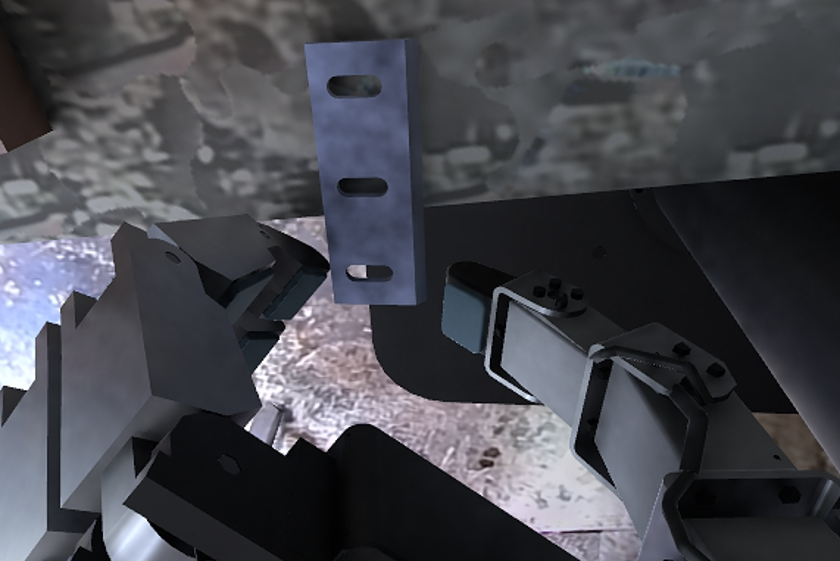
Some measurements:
The slotted metal plate has a width of 32 millimeters.
The estimate for the length of the slotted metal plate is 88 millimeters.
Along the camera's viewing axis, the slotted metal plate is 202 millimeters out.
